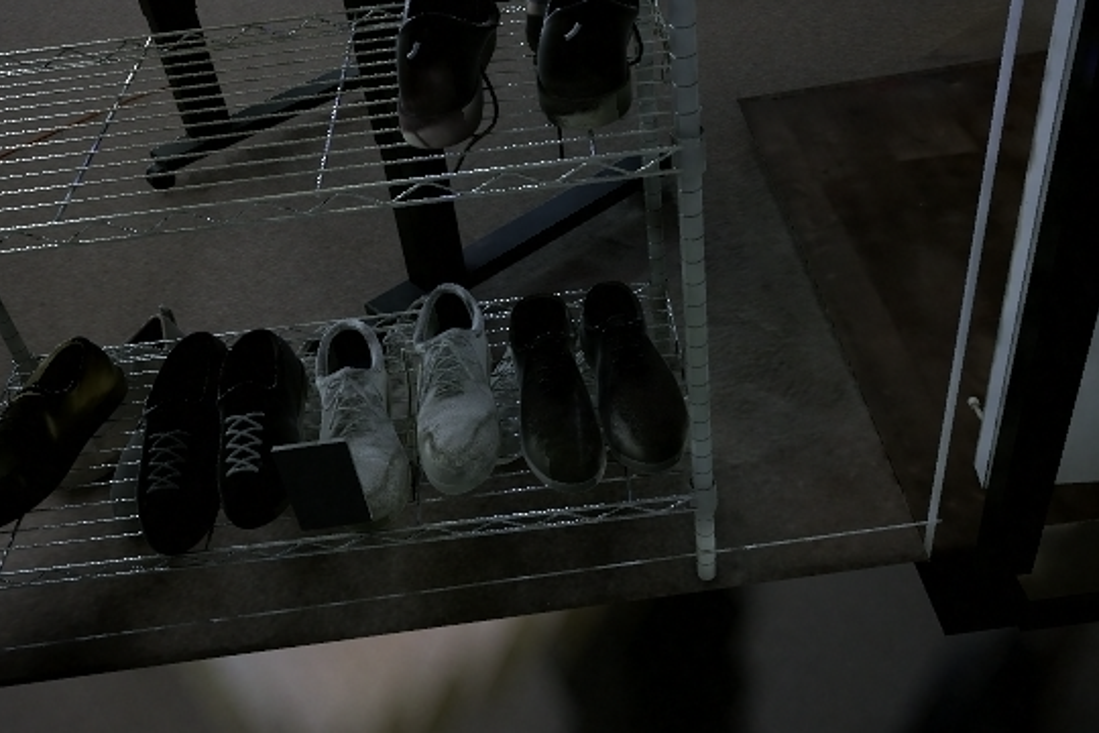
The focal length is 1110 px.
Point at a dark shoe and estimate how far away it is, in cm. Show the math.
Location: (25, 479)
Opposite edges: (0, 415), (70, 469)
Size in the image = sqrt((70 - 0)^2 + (469 - 415)^2) = 88 px
True size ≈ 10.4 cm
Distance from the camera = focal length * true size / size in the image = 1110 * 10.4 / 88 = 131.2 cm
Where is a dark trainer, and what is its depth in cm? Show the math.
Location: (277, 379)
Opposite edges: (221, 428), (302, 428)
Size in the image = 302 - 221 = 81 px
True size ≈ 9.7 cm
Distance from the camera = focal length * true size / size in the image = 1110 * 9.7 / 81 = 132.9 cm
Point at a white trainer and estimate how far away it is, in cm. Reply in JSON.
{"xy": [452, 420], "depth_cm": 126.1}
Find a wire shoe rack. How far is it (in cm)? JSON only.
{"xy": [684, 161], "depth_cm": 95.5}
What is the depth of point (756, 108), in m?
2.199
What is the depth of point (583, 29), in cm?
93.7
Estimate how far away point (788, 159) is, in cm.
203.8
